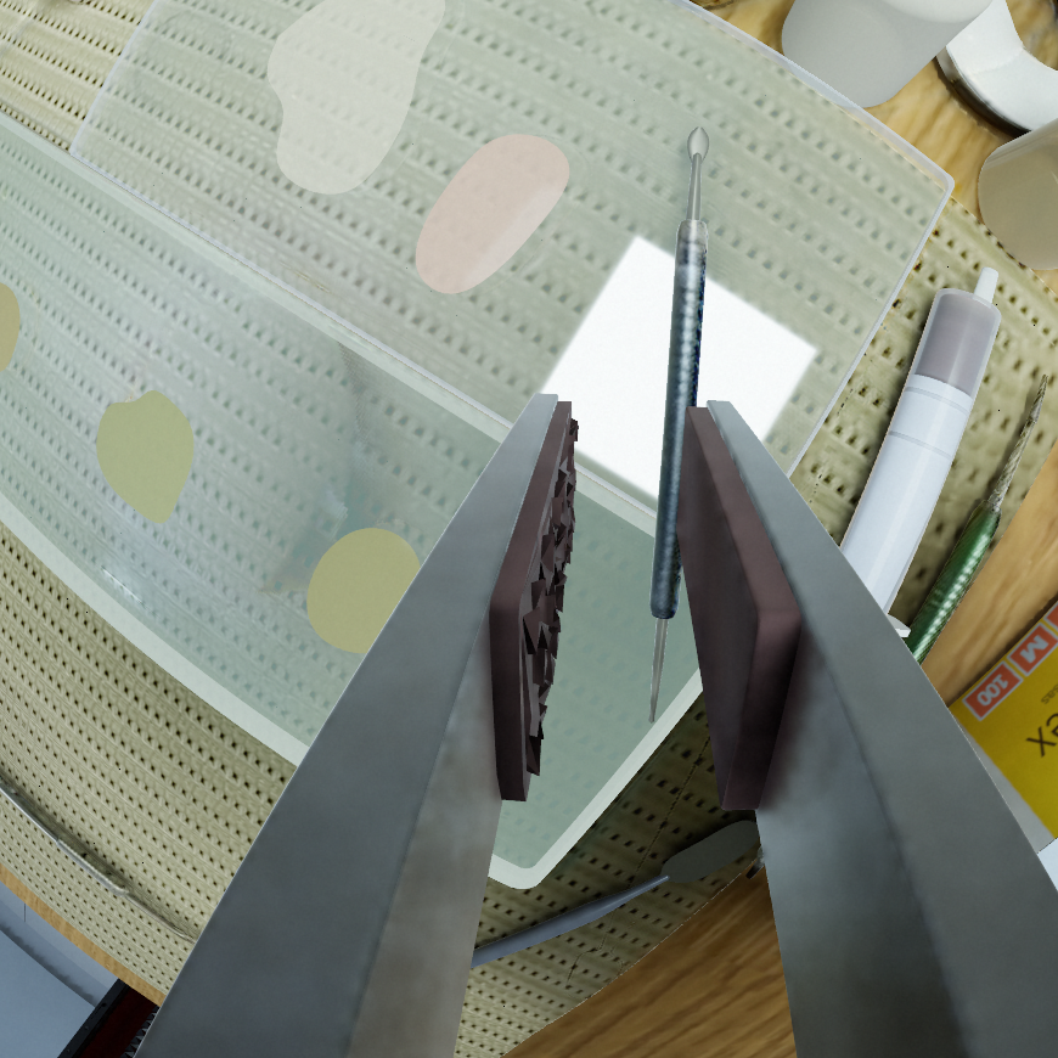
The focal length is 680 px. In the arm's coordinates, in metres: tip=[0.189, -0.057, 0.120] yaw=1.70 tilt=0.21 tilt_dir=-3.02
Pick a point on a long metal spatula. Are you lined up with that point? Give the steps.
Long metal spatula: pixel (692, 865)
Spot straight below the gripper: (625, 442)
Gap right in the image ≈ 0.023 m
Gap up in the image ≈ -0.103 m
Image right, in the arm's axes = (cos(yaw), sin(yaw)) = (cos(1.70), sin(1.70)) = (-0.129, 0.992)
Image up, in the arm's axes = (-sin(yaw), cos(yaw)) = (-0.992, -0.129)
Move = gap right × image right + gap up × image up = 0.023 × (-0.129, 0.992) + (-0.103) × (-0.992, -0.129) = (0.099, 0.036) m
Goal = tip + move = (0.189, -0.057) + (0.099, 0.036) = (0.288, -0.021) m
Distance to move = √(0.099² + 0.036²) = 0.105 m
Lined up (within 0.02 m)? 0.105 ≥ 0.02, so no
